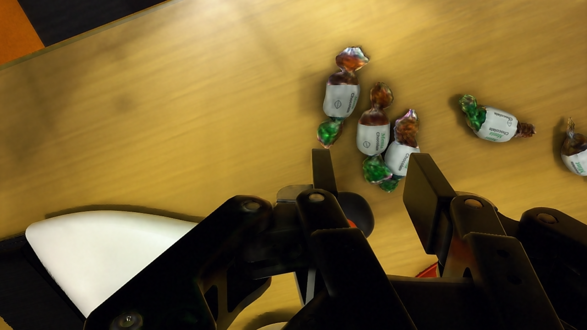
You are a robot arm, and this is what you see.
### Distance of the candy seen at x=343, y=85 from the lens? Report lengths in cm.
26.1 centimeters.

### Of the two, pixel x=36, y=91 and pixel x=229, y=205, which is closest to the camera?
Pixel x=229, y=205.

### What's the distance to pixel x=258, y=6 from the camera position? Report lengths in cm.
25.7 centimeters.

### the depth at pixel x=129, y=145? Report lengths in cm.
29.5 centimeters.

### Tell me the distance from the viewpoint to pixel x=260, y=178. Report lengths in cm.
30.5 centimeters.

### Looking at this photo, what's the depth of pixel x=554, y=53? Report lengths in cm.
26.8 centimeters.

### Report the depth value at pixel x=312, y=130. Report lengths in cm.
29.0 centimeters.

